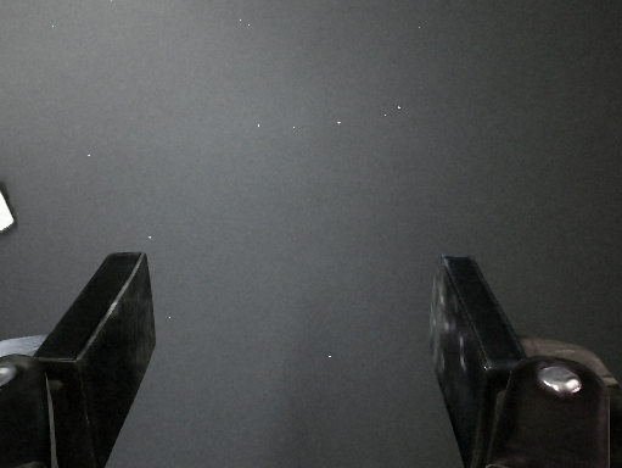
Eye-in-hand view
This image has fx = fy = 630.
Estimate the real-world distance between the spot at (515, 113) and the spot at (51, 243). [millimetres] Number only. 162
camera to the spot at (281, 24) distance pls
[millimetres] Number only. 224
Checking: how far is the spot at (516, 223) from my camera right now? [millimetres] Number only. 198
